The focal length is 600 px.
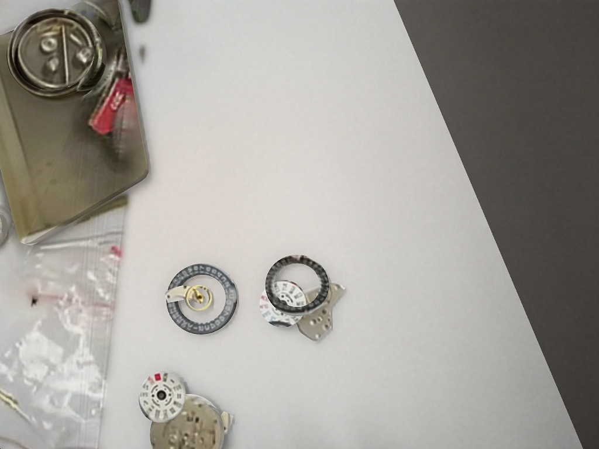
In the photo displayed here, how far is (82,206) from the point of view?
221 mm

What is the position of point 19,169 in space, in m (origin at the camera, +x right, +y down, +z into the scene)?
(-0.103, -0.020, 0.222)

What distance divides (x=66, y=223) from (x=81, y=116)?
0.133ft

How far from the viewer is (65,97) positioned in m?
0.221

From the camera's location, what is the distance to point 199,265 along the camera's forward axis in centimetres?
22.2

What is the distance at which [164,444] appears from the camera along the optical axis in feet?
0.693

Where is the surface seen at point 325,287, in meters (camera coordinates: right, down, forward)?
(0.010, 0.023, 0.219)

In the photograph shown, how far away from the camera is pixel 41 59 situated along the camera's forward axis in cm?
22.4

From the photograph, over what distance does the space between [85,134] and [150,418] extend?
0.107m

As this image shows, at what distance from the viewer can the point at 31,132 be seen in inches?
8.81

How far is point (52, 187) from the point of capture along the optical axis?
221 millimetres

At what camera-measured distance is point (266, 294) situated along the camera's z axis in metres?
0.222

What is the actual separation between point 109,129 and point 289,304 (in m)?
0.094

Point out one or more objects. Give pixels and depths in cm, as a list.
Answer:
- white day disc (164,386): 21.5 cm
- olive tray (66,91): 22.0 cm
- balance (183,295): 21.8 cm
- dark grey date ring (229,311): 22.0 cm

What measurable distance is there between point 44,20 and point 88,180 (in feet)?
0.207
